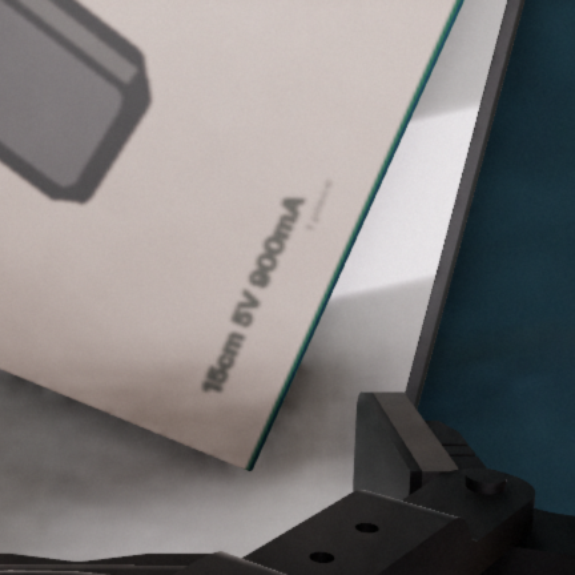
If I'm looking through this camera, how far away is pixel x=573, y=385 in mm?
Approximately 217mm.

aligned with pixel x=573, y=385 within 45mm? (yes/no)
No.

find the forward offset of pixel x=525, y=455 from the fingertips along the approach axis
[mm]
Approximately 19mm.

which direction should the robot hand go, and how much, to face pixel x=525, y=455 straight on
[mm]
Right by 80mm and down by 11mm.

